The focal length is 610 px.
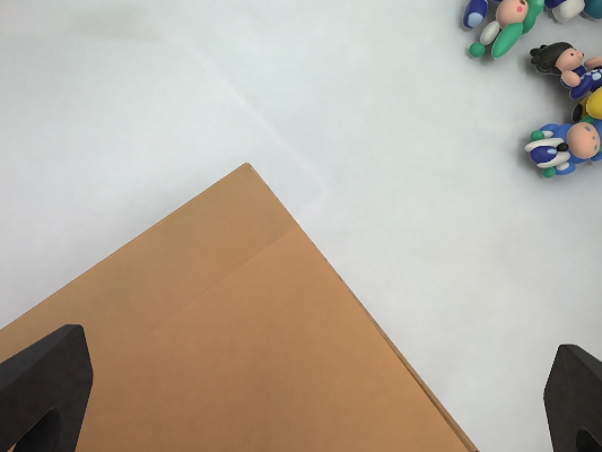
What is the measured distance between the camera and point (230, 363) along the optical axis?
9.19 inches

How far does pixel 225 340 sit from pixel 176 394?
1.05 inches

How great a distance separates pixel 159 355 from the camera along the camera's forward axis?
0.769 feet

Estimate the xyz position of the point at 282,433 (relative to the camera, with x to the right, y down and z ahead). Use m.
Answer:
(-0.007, 0.078, 0.229)

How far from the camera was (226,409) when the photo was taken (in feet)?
0.755

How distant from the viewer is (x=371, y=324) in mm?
238

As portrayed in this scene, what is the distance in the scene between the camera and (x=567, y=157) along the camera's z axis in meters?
0.412

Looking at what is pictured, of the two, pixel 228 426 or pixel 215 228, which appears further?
pixel 215 228

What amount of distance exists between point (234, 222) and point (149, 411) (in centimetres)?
8.0

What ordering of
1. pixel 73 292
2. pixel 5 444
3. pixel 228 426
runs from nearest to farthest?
1. pixel 5 444
2. pixel 228 426
3. pixel 73 292

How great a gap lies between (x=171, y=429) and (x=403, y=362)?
92 millimetres

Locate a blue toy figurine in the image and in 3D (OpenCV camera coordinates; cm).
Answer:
[548,142], at (16.8, -5.6, 40.9)

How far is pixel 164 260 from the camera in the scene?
250 mm

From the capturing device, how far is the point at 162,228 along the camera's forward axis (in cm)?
25.6

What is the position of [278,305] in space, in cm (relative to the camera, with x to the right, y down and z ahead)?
(-0.9, 3.1, 23.8)

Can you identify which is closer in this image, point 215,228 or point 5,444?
point 5,444

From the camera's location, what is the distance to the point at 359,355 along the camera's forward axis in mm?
235

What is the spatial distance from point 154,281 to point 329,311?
0.071 meters
